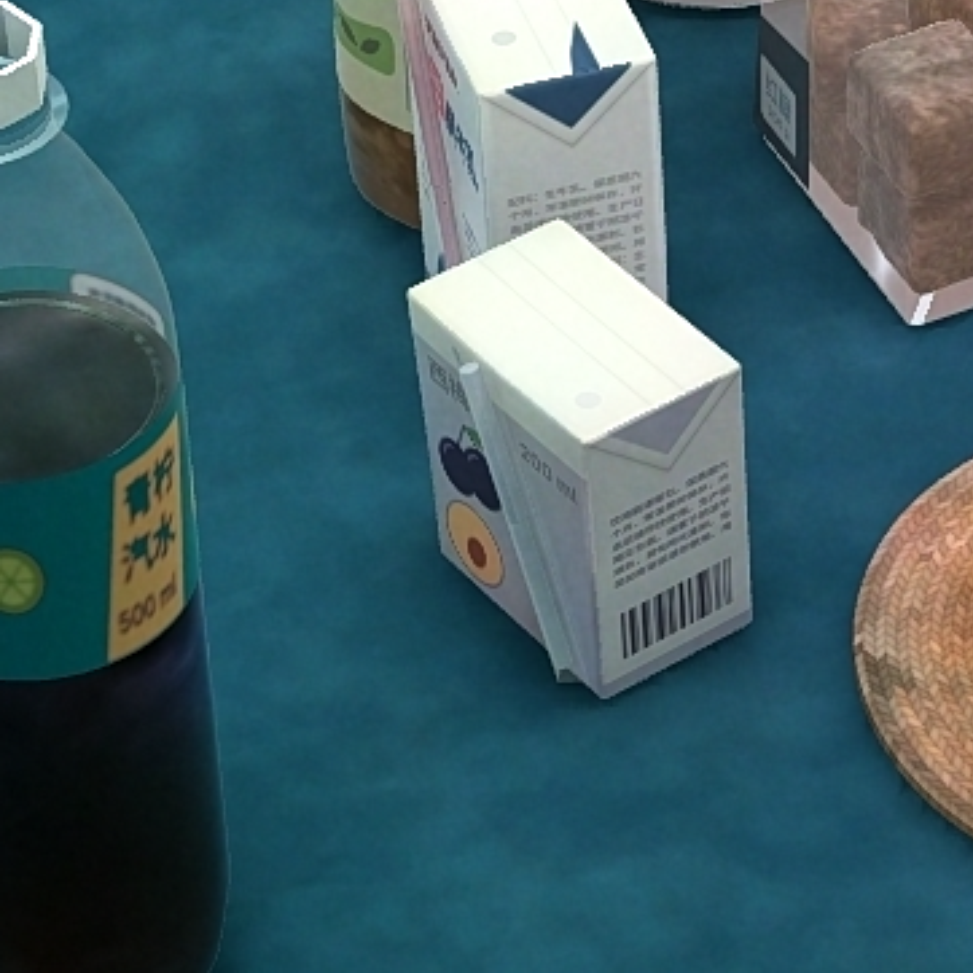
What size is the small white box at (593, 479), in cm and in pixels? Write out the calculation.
Actual size ≈ 10.3 cm
Edges: (559, 220), (621, 690)
Size in pixels = √((621 - 559)² + (690 - 220)²) = 474 px
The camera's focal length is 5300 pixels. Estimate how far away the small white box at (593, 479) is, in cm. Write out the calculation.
Distance = focal length · actual size / size in pixels = 5300 · 10.3 / 474 = 115.2 cm
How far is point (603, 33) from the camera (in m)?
1.162
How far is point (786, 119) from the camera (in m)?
1.278
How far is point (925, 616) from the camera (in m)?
1.169
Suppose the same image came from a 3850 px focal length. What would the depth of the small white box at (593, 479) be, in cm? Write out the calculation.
Distance = focal length · actual size / size in pixels = 3850 · 10.3 / 474 = 83.7 cm
